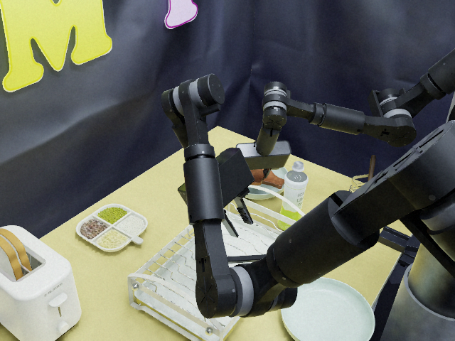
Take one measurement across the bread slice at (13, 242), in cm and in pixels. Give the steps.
Actual span ≈ 10.0 cm
Edges: (3, 228), (31, 268)
Span in the image = sqrt((31 - 3)^2 + (268 - 228)^2) = 49 px
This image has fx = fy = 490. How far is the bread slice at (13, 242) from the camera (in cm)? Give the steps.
Distance = focal length * actual span / span in the image = 490 * 10.0 / 49 = 100.0 cm
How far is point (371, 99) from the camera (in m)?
1.320
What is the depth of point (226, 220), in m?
0.959
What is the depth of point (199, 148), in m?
0.810
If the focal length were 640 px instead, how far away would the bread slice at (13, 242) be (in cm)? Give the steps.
Distance = focal length * actual span / span in the image = 640 * 10.0 / 49 = 130.6 cm
